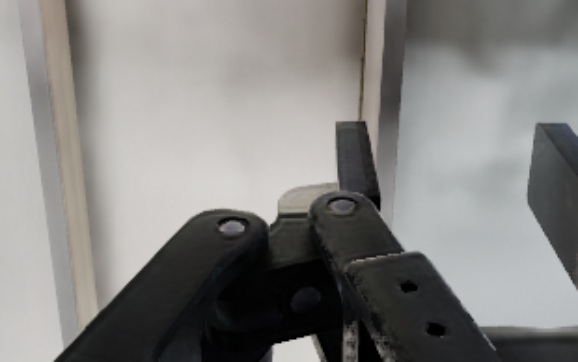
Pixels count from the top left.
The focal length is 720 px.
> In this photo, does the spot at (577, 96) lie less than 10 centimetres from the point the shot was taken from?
no
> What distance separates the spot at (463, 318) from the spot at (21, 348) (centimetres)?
about 20.2 centimetres
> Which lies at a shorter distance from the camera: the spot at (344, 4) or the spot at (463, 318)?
the spot at (463, 318)
